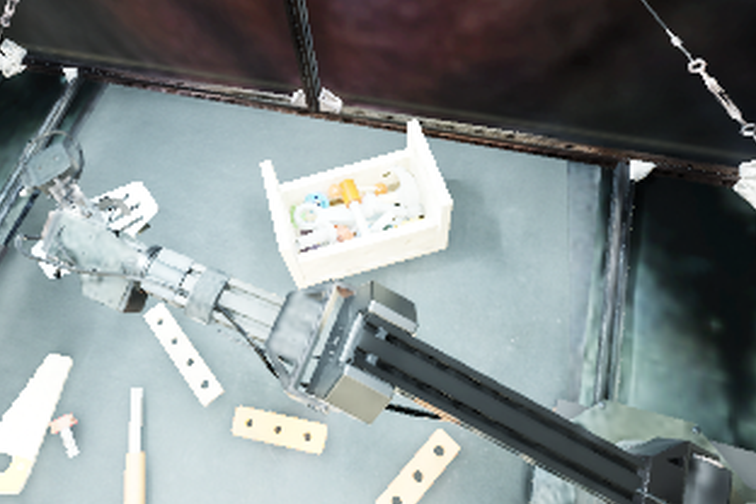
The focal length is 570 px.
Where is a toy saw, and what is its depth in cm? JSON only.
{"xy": [30, 422], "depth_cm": 72.3}
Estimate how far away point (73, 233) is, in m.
0.549
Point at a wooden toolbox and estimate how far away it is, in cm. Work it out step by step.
Pixel: (347, 260)
Opposite edges: (274, 227), (442, 181)
Apparent size = √((442 - 274)² + (227 - 181)²) = 174 px
Actual size ≈ 20.3 cm
Depth = focal length · actual size / apparent size = 570 · 20.3 / 174 = 66.5 cm
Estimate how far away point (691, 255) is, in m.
0.706
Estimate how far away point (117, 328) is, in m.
0.774
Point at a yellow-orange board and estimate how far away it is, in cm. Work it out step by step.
Pixel: (287, 425)
Opposite edges: (235, 420), (324, 439)
Apparent size = √((324 - 235)² + (439 - 420)²) = 91 px
Actual size ≈ 10.9 cm
Depth = focal length · actual size / apparent size = 570 · 10.9 / 91 = 68.3 cm
